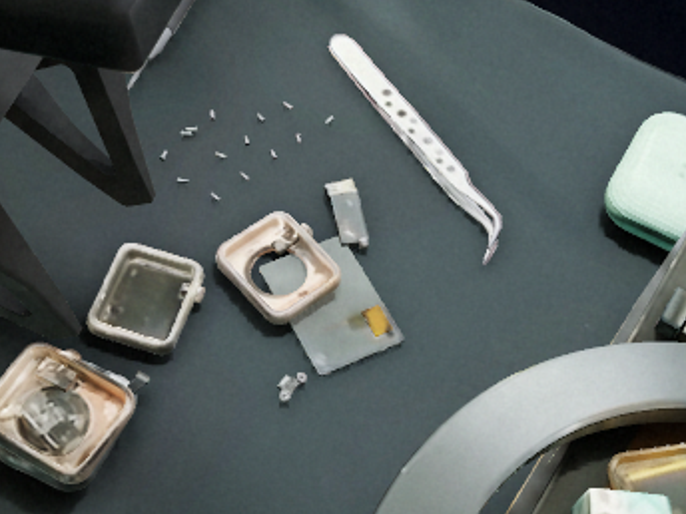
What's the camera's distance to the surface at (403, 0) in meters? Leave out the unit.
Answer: 0.588
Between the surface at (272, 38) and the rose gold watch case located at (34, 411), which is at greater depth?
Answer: surface at (272, 38)
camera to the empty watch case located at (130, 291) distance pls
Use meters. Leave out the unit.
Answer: 0.494
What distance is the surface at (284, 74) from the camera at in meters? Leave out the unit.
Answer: 0.560
